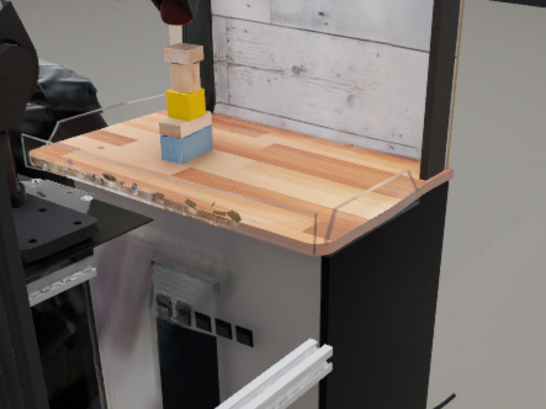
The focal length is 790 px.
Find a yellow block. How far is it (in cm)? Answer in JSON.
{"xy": [185, 102], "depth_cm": 83.2}
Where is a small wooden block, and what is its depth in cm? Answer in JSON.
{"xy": [189, 53], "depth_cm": 80.8}
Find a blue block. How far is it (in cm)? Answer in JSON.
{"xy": [178, 145], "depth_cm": 83.9}
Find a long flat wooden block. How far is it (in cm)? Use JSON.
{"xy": [180, 127], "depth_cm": 82.9}
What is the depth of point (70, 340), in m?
1.24
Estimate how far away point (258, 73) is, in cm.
96.0
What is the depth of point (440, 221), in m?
0.89
